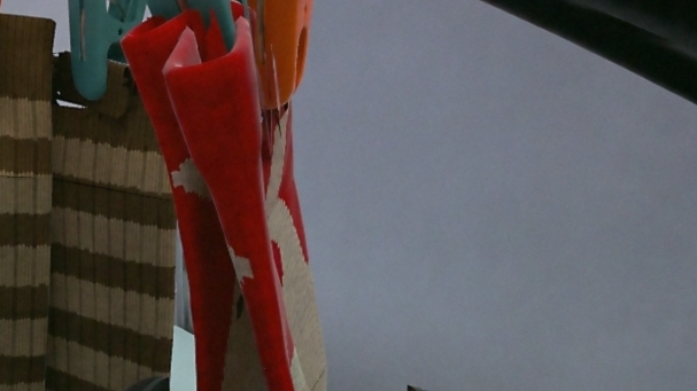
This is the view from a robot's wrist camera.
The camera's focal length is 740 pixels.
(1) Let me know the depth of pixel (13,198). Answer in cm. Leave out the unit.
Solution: 23.6
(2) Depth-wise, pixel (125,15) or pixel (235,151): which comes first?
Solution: pixel (235,151)
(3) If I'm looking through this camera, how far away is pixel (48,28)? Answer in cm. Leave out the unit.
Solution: 23.3
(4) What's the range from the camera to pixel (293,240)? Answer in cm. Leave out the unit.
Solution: 19.9
